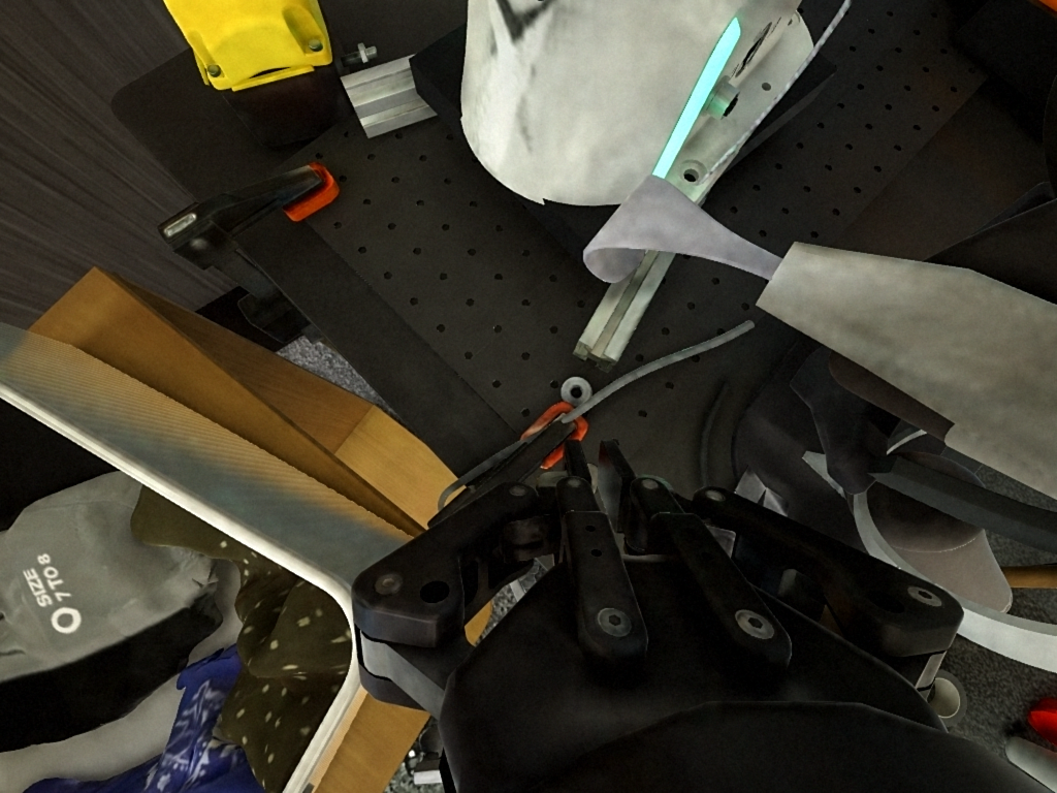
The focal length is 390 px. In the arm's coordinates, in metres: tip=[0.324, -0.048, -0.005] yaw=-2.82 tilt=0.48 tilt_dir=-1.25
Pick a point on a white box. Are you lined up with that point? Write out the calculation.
White box: at (275, 505)
Spot straight below the gripper: (568, 463)
Offset right in the picture ≈ -0.150 m
Offset up in the picture ≈ -0.026 m
Picture right, in the arm's axes = (cos(yaw), sin(yaw)) = (cos(-2.82), sin(-2.82)) = (-0.949, -0.316)
Picture up, in the arm's axes = (-sin(yaw), cos(yaw)) = (0.316, -0.949)
Move = offset right × picture right + offset up × picture up = -0.150 × (-0.949, -0.316) + (-0.026) × (0.316, -0.949) = (0.134, 0.072) m
New position = tip + move = (0.324, -0.048) + (0.134, 0.072) = (0.458, 0.024) m
Distance to move = √(0.134² + 0.072²) = 0.152 m
Lined up (within 0.02 m)? 0.152 ≥ 0.02, so no
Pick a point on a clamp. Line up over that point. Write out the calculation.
Clamp: at (188, 233)
Spot straight below the gripper: (568, 463)
Offset right in the picture ≈ -0.221 m
Offset up in the picture ≈ 0.121 m
Picture right, in the arm's axes = (cos(yaw), sin(yaw)) = (cos(-2.82), sin(-2.82)) = (-0.949, -0.316)
Picture up, in the arm's axes = (-sin(yaw), cos(yaw)) = (0.316, -0.949)
Move = offset right × picture right + offset up × picture up = -0.221 × (-0.949, -0.316) + 0.121 × (0.316, -0.949) = (0.248, -0.045) m
New position = tip + move = (0.324, -0.048) + (0.248, -0.045) = (0.572, -0.093) m
Distance to move = √(0.248² + (-0.045)²) = 0.252 m
Lined up before the move (within 0.02 m)? 0.252 ≥ 0.02, so no
